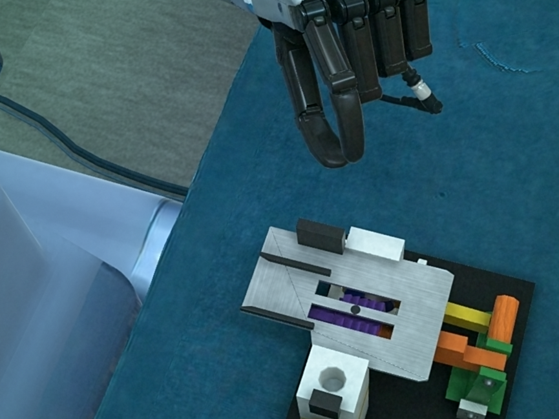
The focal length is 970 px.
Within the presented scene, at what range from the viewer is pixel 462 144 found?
87.1cm

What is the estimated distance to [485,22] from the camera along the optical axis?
3.060 feet

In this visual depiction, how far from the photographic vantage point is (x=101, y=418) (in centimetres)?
77.7

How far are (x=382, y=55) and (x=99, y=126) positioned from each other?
4.214ft

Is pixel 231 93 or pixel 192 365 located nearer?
pixel 192 365

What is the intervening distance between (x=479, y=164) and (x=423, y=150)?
0.167 ft

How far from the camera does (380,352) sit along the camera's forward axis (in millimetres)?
668

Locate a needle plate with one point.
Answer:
(278,294)

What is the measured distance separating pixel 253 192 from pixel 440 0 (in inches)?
10.80

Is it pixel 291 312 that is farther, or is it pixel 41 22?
pixel 41 22

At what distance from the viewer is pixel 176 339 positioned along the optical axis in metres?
0.803

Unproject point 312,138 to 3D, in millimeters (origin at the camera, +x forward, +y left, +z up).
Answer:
(563, -19, 41)

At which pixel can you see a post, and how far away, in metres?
[359, 239], 0.704 metres

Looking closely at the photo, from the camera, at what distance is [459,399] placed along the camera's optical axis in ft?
2.431

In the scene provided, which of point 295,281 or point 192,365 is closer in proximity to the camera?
point 295,281

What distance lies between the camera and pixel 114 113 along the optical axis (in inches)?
69.53

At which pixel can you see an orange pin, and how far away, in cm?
(508, 303), 70.1 cm

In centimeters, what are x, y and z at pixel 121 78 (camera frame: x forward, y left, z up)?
(180.3, 29.4, 24.3)

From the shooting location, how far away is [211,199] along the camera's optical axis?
2.833ft

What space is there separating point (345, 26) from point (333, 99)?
0.043 m
